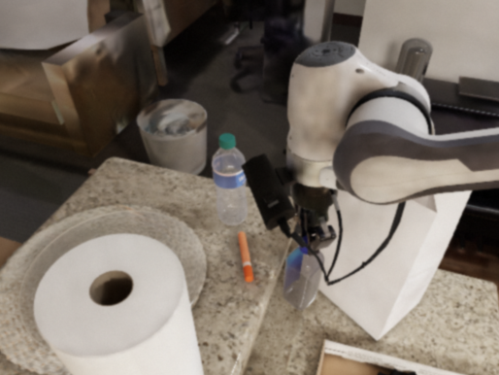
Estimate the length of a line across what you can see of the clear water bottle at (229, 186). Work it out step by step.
True span ≈ 5.8 cm
Endpoints: (215, 187), (245, 185)
Span in pixels = sqrt((245 - 215)^2 + (187 - 185)^2) = 30 px
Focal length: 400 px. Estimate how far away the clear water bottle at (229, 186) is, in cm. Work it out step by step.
Depth = focal length * true span / span in pixels = 400 * 5.8 / 30 = 77.3 cm
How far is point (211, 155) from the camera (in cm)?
260.9
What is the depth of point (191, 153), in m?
2.31
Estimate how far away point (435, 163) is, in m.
0.40
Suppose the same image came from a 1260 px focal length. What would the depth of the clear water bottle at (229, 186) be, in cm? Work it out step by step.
Depth = focal length * true span / span in pixels = 1260 * 5.8 / 30 = 243.6 cm
